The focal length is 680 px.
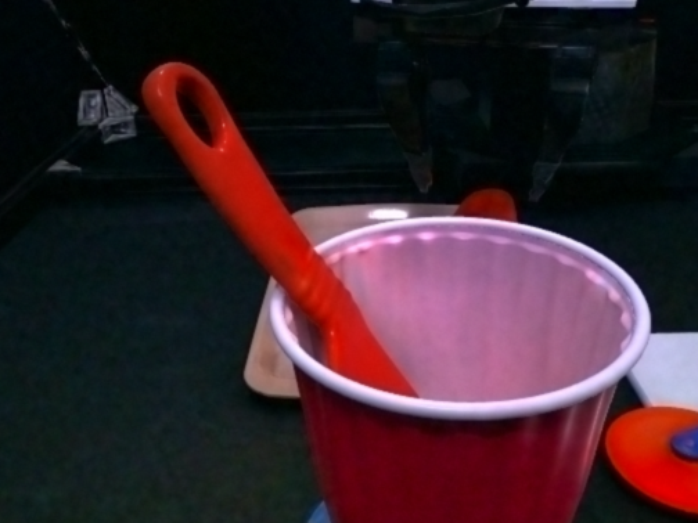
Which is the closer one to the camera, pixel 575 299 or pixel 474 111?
pixel 575 299

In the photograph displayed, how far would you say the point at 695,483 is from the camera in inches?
9.85

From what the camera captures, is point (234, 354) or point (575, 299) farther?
point (234, 354)

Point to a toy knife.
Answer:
(324, 292)

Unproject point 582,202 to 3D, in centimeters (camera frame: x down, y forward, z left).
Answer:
(-4.4, 52.1, -17.7)

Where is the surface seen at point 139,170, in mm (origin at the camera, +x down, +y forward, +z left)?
(-74, 561, 172)

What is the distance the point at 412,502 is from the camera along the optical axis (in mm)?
166

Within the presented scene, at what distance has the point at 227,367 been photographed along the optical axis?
0.345 metres

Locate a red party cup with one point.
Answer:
(511, 346)

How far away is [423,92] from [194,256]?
7.23 inches

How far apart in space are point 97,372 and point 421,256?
198 millimetres

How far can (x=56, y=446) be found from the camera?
0.296 m

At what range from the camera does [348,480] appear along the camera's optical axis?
17.6 centimetres

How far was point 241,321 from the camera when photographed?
1.259 ft

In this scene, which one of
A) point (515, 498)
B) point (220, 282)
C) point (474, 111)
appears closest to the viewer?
point (515, 498)

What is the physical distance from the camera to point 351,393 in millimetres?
150

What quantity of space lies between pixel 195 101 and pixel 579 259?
0.121 m

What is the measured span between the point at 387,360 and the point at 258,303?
197 millimetres

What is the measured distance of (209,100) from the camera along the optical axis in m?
0.188
